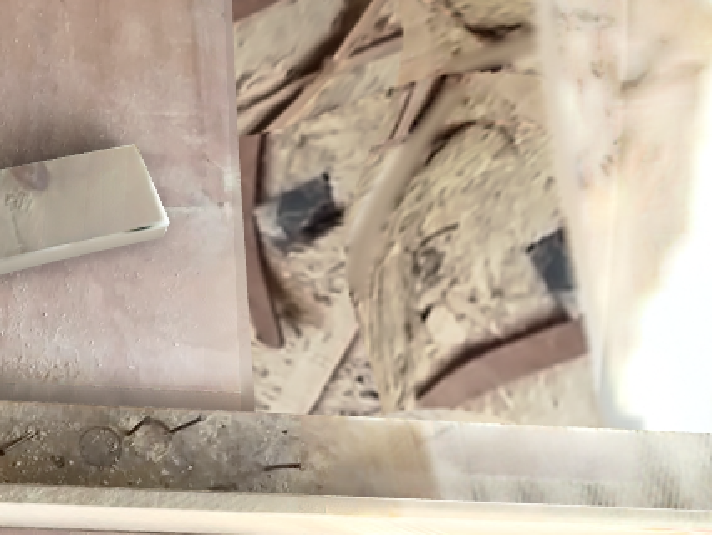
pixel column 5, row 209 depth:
1.31 m
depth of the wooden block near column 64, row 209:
1.32 m
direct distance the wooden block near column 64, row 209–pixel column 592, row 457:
0.34 m
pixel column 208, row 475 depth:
1.29 m
